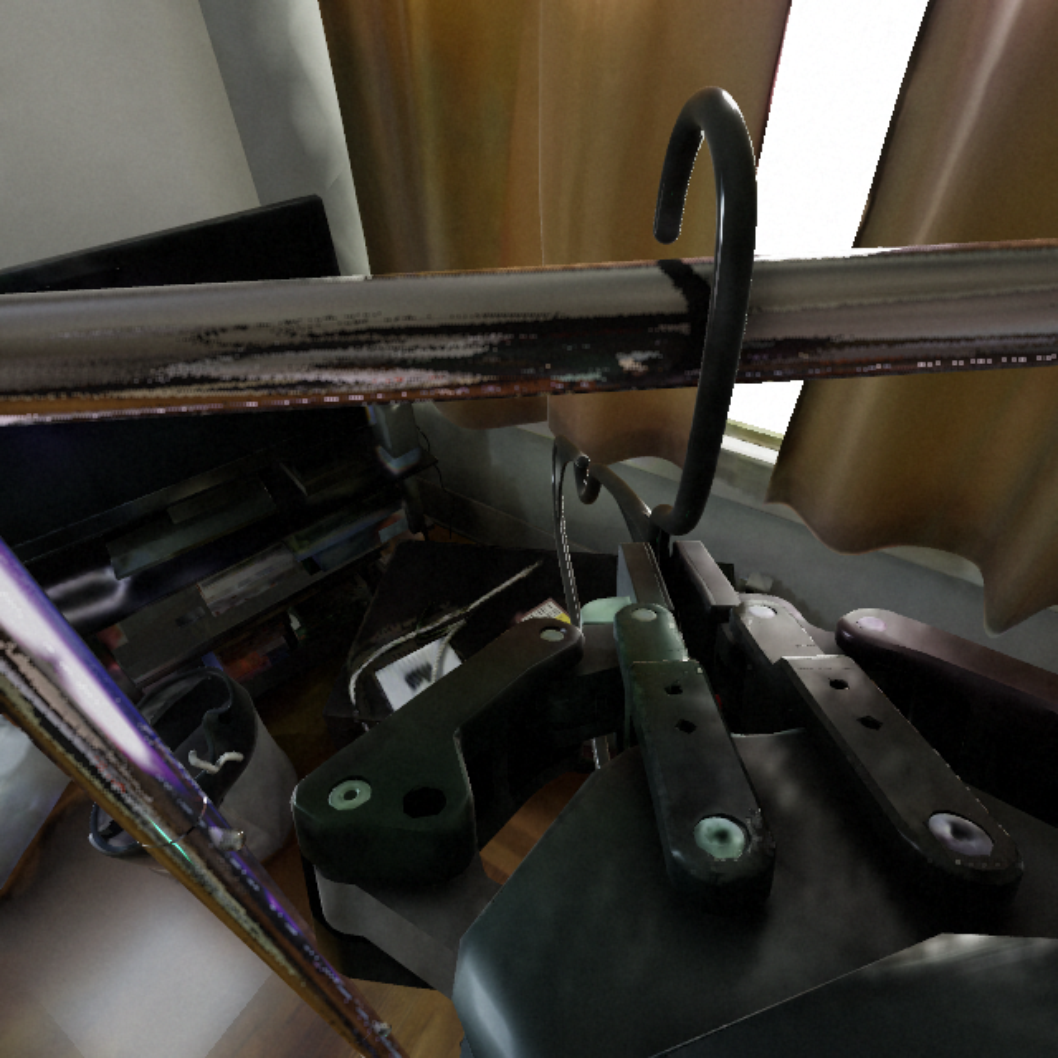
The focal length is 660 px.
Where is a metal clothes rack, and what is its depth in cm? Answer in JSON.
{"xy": [70, 346], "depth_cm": 11.1}
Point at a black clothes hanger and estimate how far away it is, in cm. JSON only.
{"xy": [738, 230], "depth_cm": 9.9}
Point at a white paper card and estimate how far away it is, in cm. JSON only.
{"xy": [410, 680], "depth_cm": 146.7}
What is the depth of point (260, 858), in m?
1.617
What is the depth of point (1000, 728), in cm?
10.3
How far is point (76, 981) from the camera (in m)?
1.446
